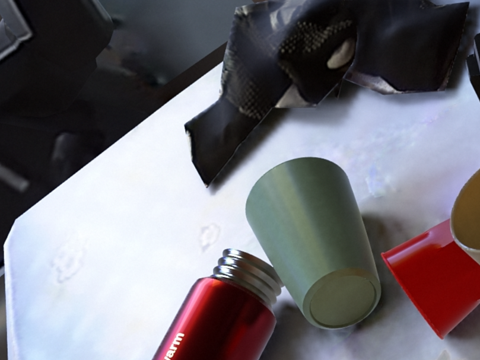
1. What depth does the camera see the green cup near [289, 215] at?
About 1.45m.
2. Measure the width of the green cup near [289, 215] from the image.
It's about 0.07m across.
3. wondering how long the green cup near [289, 215] is
Best guess, 0.12m.
